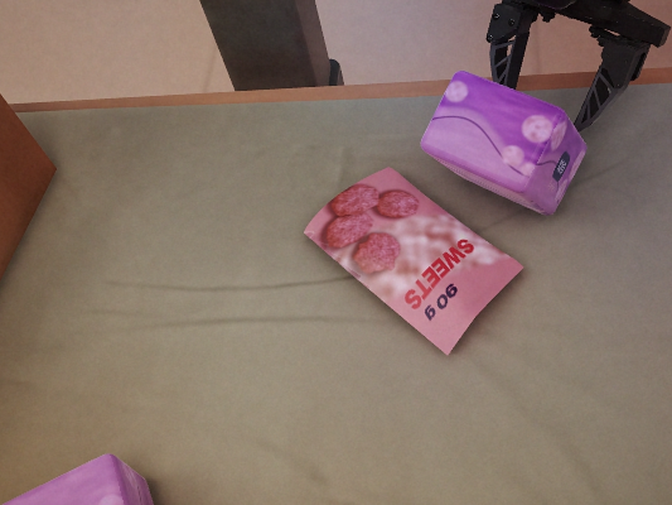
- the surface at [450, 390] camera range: 61 centimetres
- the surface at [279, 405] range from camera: 63 centimetres
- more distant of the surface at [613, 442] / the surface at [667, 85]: The surface at [667, 85]
